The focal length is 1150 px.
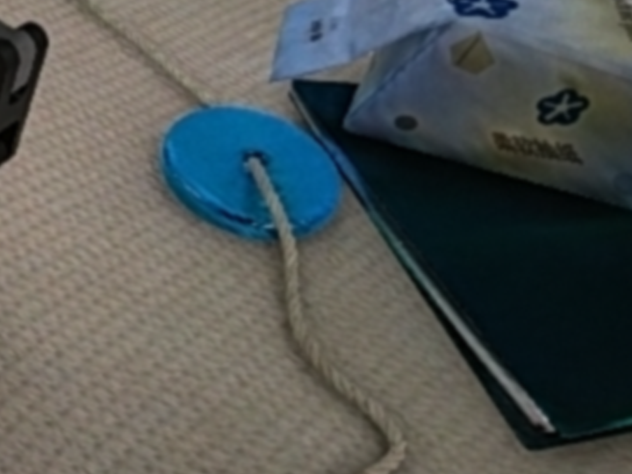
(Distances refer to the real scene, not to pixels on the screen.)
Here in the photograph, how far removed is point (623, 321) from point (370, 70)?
0.735 feet

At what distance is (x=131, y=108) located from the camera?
682 mm

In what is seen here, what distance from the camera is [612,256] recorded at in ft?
2.245

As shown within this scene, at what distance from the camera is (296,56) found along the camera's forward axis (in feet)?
2.213

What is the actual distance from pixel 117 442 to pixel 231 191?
18.2 centimetres

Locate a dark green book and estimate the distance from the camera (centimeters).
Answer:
(605, 284), 65.9 centimeters

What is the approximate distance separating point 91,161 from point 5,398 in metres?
0.185

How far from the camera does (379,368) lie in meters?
0.570

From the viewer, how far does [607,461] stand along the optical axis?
0.569m

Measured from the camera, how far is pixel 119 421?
1.615 ft

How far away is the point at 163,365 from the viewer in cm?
52.6

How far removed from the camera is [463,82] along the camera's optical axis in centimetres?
68.5

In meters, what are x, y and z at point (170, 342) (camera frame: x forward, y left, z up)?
(0.539, 0.069, -0.050)

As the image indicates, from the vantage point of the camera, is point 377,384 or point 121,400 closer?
point 121,400

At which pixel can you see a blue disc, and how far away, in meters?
[217,147], 0.646 meters

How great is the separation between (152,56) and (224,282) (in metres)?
0.207

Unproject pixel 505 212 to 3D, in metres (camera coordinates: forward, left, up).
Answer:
(0.687, -0.110, 0.014)
